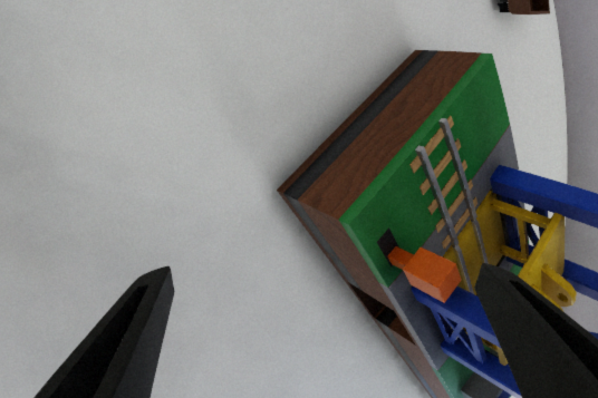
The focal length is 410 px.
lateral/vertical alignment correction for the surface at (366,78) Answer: Correction is 31 mm right and 37 mm up.
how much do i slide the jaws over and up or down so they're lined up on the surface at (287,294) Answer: 9 mm left and 69 mm down.
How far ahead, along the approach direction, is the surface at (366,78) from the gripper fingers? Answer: I'd say 122 mm.
